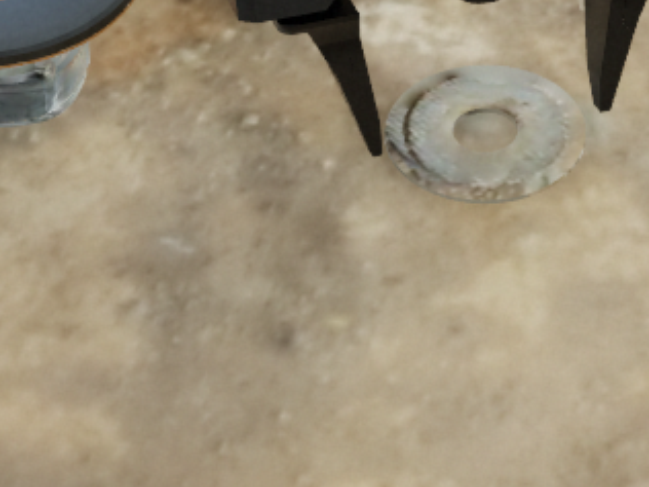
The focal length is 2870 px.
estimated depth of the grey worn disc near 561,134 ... 110.2 cm
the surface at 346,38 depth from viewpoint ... 104.7 cm
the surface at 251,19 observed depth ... 102.4 cm
